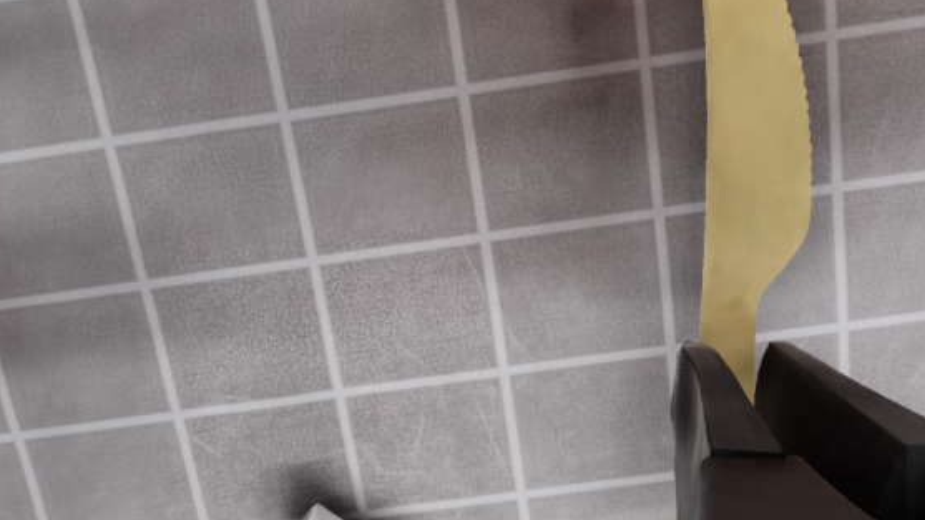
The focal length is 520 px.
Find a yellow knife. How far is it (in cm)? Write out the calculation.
Pixel: (773, 102)
Edges: (705, 184), (809, 184)
Apparent size = 809 - 705 = 104 px
Physical size ≈ 2.2 cm
Distance from the camera = focal length * physical size / apparent size = 520 * 2.2 / 104 = 11.0 cm
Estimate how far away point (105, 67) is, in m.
0.13
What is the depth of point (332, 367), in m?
0.15
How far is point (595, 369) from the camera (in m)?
0.15
